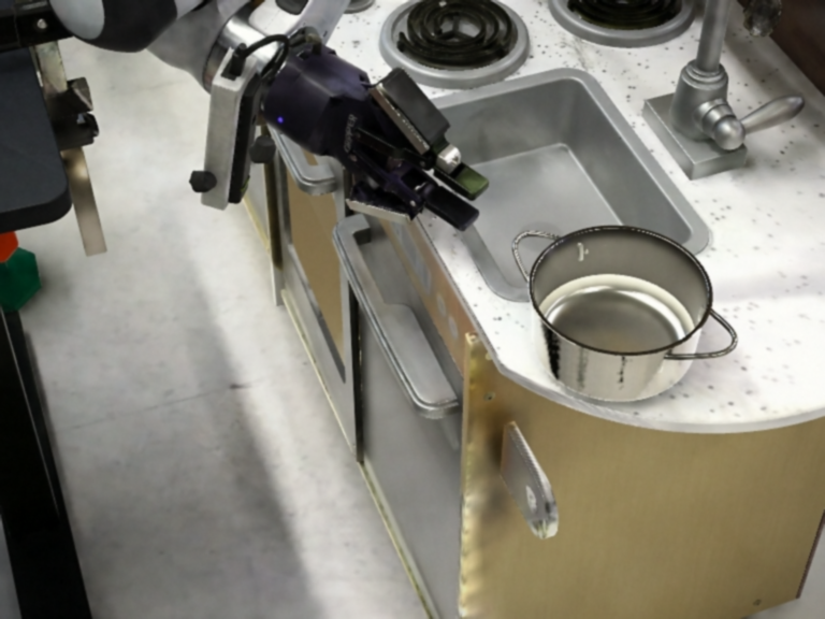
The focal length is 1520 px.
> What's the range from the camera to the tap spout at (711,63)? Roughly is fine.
4 feet
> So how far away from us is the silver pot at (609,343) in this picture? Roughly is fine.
4 feet
